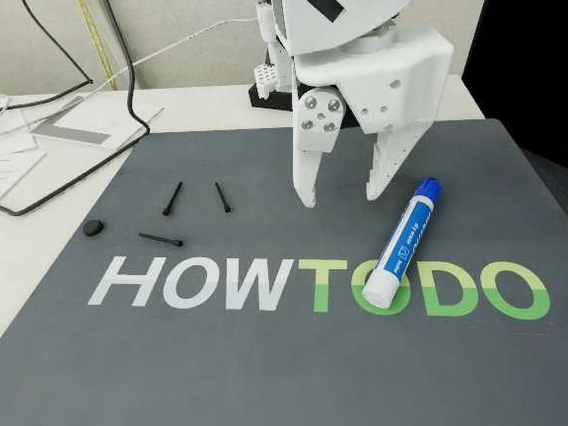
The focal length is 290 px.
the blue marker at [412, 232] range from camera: 0.200 m
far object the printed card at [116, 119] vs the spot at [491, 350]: the printed card at [116, 119]
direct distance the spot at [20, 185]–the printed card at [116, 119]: 0.130 m
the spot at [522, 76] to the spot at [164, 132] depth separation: 0.783 m
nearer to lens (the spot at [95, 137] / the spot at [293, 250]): the spot at [293, 250]
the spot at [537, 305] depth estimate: 0.172 m
